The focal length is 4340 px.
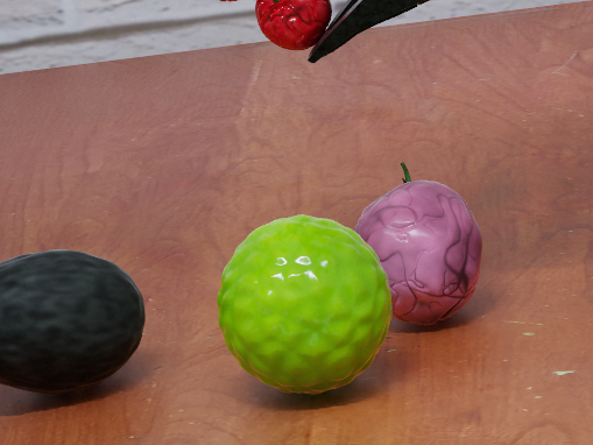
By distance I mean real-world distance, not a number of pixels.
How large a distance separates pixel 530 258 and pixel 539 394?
182mm

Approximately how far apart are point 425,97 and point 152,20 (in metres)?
0.218

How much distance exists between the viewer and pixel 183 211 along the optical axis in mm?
2036

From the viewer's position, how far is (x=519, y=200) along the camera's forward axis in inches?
77.71

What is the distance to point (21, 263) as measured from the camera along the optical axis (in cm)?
177.6

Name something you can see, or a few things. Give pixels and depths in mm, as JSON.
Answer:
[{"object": "dark avocado", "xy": [32, 324], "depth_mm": 1761}, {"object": "green round fruit", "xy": [306, 311], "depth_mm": 1713}, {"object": "pink round produce", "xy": [423, 287], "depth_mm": 1794}]

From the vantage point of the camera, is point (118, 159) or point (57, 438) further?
point (118, 159)

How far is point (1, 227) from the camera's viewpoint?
205.4 cm

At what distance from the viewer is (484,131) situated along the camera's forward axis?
2095mm

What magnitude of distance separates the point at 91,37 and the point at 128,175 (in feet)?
0.780

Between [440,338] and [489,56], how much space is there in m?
0.453

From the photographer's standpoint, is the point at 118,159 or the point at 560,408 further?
the point at 118,159

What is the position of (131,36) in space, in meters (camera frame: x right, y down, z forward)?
(-0.089, -0.100, 2.333)

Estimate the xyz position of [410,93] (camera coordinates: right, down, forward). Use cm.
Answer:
(5.7, -6.5, 218.2)

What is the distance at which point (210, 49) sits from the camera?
2329 millimetres

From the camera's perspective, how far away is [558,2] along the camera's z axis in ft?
7.593

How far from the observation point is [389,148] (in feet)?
6.856

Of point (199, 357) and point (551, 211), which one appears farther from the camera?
point (551, 211)
